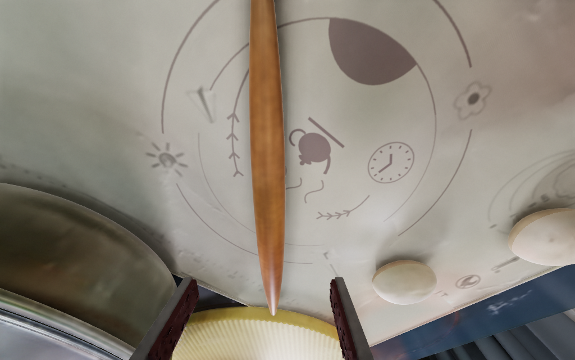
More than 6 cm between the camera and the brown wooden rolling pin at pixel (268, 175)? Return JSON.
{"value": true}
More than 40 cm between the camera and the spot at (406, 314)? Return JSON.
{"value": false}
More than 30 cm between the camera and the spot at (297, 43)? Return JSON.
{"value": false}
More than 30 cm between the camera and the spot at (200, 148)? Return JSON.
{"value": false}
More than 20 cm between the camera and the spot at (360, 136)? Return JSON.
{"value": false}
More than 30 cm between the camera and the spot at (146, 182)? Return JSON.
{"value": false}
